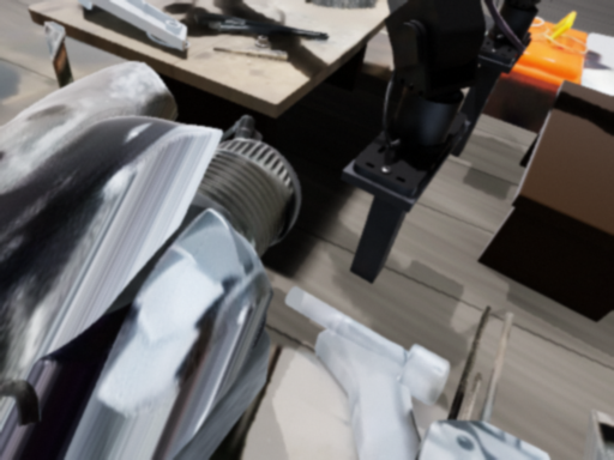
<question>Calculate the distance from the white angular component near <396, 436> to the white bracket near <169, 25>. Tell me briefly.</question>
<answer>I'd say 61.1cm.</answer>
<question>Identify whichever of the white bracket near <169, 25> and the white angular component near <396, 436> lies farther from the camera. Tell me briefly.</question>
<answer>The white bracket.</answer>
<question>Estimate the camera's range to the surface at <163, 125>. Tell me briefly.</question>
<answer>That's 22.9cm.</answer>
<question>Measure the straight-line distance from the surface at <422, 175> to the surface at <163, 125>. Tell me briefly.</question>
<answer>Estimated: 26.6cm.</answer>
